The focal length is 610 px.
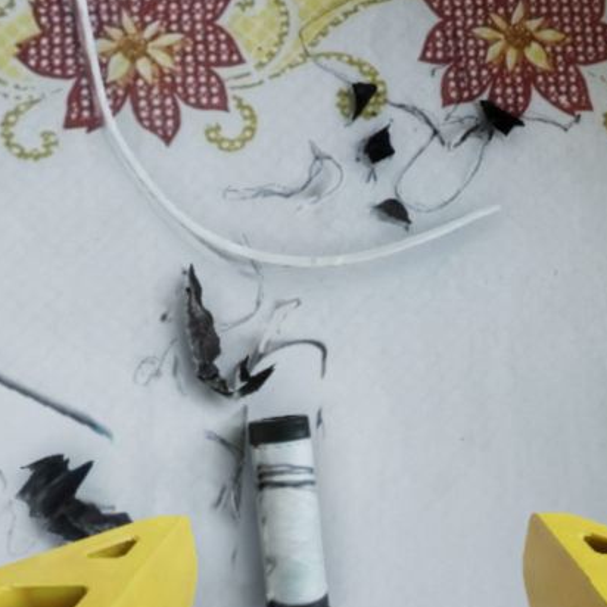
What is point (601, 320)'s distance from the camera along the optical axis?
0.194m

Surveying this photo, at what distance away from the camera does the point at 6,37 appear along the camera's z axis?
0.695 ft

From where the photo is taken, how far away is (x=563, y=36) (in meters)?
0.207

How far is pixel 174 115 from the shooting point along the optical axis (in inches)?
8.15

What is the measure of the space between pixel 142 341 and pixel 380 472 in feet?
0.285

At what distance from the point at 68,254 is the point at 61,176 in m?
0.025

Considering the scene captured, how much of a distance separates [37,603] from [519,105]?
197mm

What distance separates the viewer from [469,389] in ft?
0.633

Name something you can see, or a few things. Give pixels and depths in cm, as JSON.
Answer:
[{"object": "whitish cylinder", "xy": [279, 517], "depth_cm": 17.2}, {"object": "dark scrap", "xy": [201, 339], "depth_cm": 19.1}, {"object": "white curved strand", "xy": [93, 55], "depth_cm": 20.5}]

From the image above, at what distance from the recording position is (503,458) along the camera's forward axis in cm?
19.0

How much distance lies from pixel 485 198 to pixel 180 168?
0.330 ft

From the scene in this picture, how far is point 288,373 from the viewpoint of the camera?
0.642 ft

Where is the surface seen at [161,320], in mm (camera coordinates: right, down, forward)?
(-44, 6, 199)

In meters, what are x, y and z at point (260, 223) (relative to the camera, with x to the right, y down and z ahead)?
(-0.013, -0.026, 0.202)

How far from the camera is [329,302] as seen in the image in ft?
0.650
